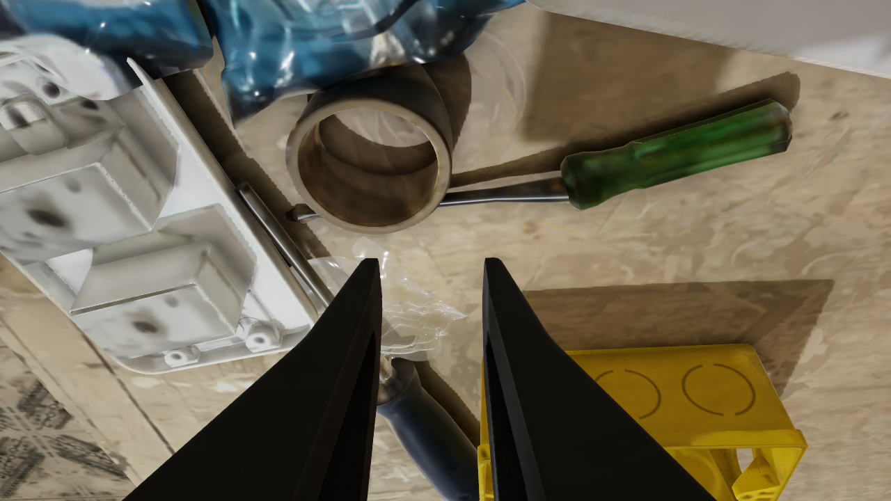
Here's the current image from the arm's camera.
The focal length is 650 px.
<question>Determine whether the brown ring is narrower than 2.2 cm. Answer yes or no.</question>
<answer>no</answer>
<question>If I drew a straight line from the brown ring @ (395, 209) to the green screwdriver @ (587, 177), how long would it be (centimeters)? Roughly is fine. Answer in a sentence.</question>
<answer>In the real scene, the brown ring @ (395, 209) and the green screwdriver @ (587, 177) are separated by 5 cm, point to point.</answer>
